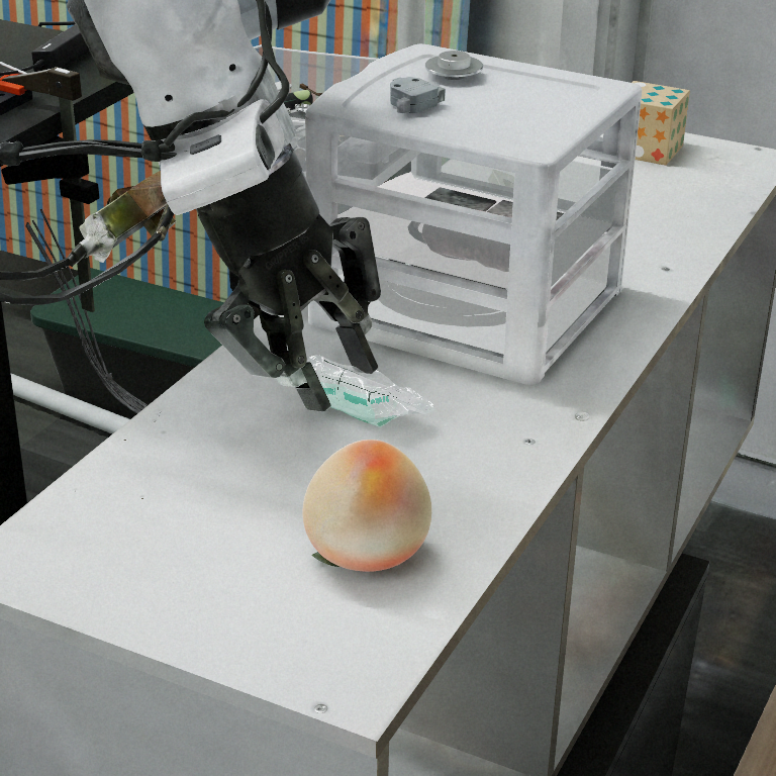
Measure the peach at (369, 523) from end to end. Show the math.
True span ≈ 7.7 cm
Endpoints: (350, 443), (381, 569)
Span in the image = √((381 - 350)² + (569 - 443)²) = 130 px
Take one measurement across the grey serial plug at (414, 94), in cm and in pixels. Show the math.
True span ≈ 4.1 cm
Endpoints: (390, 94), (445, 94)
Span in the image = 445 - 390 = 55 px
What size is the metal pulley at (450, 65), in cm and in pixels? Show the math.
True span ≈ 4.3 cm
Endpoints: (425, 65), (482, 65)
Span in the image = 482 - 425 = 57 px
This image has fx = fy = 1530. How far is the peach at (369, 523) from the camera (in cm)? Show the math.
Depth = focal length × true span / span in the image = 1530 × 7.7 / 130 = 90.6 cm
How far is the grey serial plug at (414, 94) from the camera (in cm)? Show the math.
Depth = focal length × true span / span in the image = 1530 × 4.1 / 55 = 114.1 cm
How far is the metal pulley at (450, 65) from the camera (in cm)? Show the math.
Depth = focal length × true span / span in the image = 1530 × 4.3 / 57 = 115.4 cm
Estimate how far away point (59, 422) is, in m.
2.52
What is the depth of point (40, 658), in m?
0.90
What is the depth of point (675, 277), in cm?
126.6
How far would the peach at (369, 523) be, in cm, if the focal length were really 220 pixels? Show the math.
Depth = focal length × true span / span in the image = 220 × 7.7 / 130 = 13.0 cm
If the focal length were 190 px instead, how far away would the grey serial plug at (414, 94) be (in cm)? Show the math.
Depth = focal length × true span / span in the image = 190 × 4.1 / 55 = 14.2 cm
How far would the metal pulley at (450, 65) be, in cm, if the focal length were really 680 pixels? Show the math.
Depth = focal length × true span / span in the image = 680 × 4.3 / 57 = 51.3 cm
